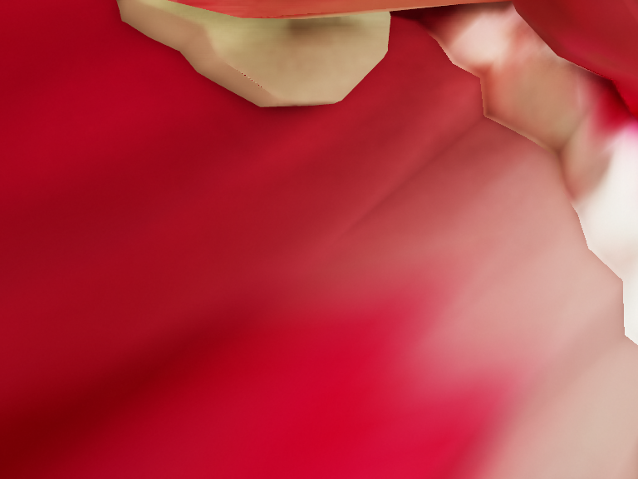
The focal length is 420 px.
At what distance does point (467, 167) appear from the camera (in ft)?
0.142

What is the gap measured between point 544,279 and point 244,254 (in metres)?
0.026

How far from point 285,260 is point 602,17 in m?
0.026

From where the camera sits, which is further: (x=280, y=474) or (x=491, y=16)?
(x=491, y=16)

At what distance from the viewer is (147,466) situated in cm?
2.6

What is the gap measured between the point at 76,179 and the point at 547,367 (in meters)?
0.040

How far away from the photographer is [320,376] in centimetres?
3.1

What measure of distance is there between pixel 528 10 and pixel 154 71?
3.2cm

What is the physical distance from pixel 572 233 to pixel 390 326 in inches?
0.84

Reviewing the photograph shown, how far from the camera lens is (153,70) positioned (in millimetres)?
40

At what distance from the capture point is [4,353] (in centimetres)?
2.8

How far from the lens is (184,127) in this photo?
0.039 metres

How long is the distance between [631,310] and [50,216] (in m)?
0.049

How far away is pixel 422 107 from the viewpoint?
46 mm

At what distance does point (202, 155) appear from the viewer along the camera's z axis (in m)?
0.038

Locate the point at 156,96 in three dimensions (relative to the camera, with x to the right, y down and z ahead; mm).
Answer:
(-15, -13, 39)

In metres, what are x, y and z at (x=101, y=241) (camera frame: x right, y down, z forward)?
(-0.017, 0.000, 0.033)

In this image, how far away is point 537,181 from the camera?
1.69 inches

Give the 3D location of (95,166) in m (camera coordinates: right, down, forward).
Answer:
(-0.018, -0.006, 0.035)
